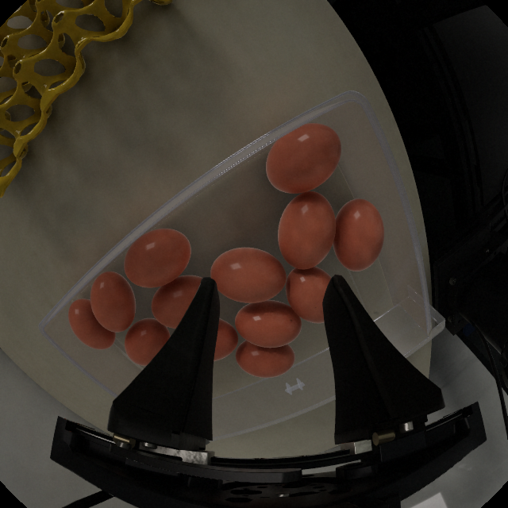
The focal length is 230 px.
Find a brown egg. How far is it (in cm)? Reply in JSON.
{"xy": [302, 224], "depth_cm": 14.8}
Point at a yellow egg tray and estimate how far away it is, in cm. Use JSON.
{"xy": [78, 67], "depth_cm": 9.2}
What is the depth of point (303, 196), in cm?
15.3
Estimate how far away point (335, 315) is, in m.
0.095
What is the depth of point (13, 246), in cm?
17.0
